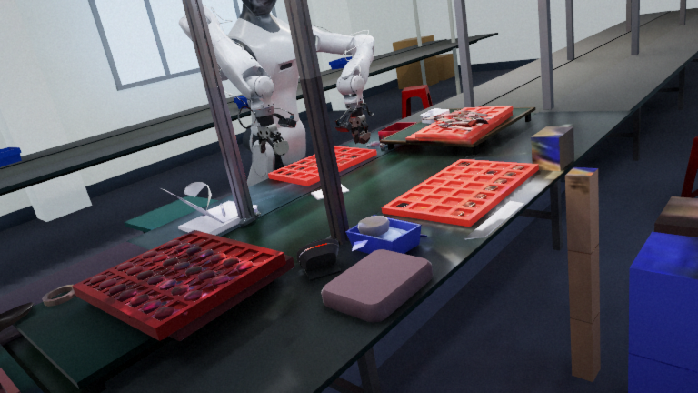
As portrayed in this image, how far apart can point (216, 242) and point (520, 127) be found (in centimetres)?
147.4

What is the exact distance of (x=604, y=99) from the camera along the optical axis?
2.40 metres

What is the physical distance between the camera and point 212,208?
71.51 inches

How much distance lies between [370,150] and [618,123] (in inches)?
39.55

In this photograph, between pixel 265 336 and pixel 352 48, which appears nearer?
pixel 265 336

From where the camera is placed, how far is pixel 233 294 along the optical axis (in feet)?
3.47

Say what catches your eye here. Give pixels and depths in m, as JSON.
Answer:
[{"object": "red tray", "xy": [184, 268], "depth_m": 1.163}, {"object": "grey disc", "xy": [382, 226], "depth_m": 1.289}]

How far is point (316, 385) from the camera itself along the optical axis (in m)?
0.86

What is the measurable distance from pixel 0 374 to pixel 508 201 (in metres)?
1.27

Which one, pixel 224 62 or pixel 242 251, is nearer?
pixel 242 251

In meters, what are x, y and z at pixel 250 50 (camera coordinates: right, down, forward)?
(-0.406, -0.600, 2.059)

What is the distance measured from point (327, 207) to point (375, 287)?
0.36 meters

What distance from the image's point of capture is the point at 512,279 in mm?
2443

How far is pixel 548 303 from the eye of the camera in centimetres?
221.2

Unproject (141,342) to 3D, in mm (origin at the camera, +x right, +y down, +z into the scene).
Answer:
(-417, 293, 1006)

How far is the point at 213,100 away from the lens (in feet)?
5.02

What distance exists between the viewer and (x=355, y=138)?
218.4 cm

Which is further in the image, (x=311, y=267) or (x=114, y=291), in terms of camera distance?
(x=311, y=267)
